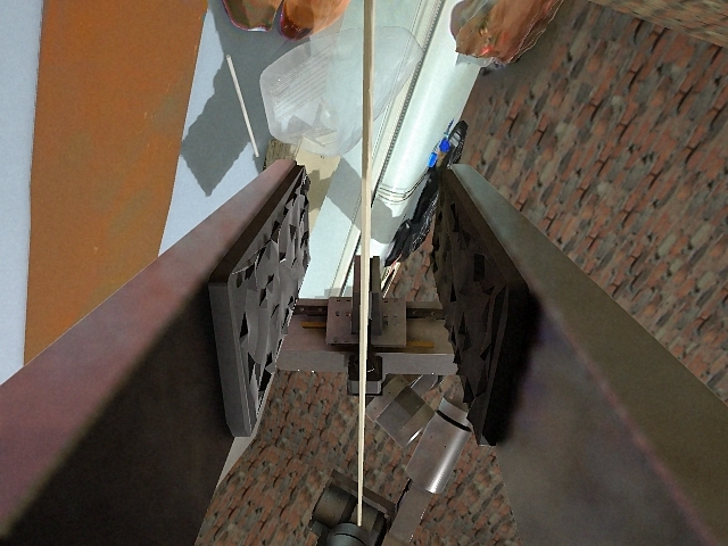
Operator: Less than 200 millimetres from the camera: is that where the surface at (435, 258) is?
Robot: yes
Operator: Quick one: the surface at (175, 107) or the surface at (427, 477), which is farther out from the camera? Answer in a sentence.
Robot: Between the surface at (427, 477) and the surface at (175, 107), the more distant from the lens is the surface at (427, 477).
Operator: Is the surface at (282, 192) less than 29 millimetres from the camera?
Robot: no
Operator: Farther one, the surface at (143, 190) or the surface at (176, 449)? Answer in a sentence.
Robot: Between the surface at (143, 190) and the surface at (176, 449), the more distant from the lens is the surface at (143, 190).
